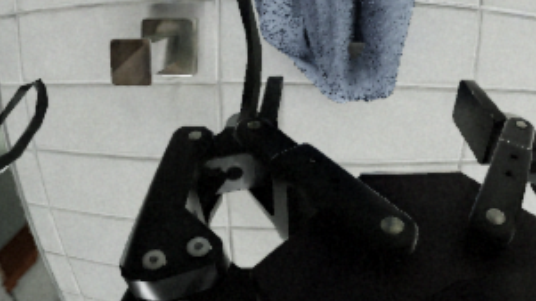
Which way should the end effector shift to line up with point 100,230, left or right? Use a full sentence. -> With the gripper as reference, point 100,230 sits to the left.
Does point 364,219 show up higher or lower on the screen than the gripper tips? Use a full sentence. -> In the photo, point 364,219 appears lower than the gripper tips.
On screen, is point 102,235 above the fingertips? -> No.
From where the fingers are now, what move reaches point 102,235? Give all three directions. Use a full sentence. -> The TCP reaches point 102,235 after a tool-frame translation of 27.0 cm to the left, 22.9 cm down and 8.2 cm forward.
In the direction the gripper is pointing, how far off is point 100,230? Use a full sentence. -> Ignoring sideways offset, point 100,230 is ahead of the fingertips along the gripper's axis by 8.4 cm.
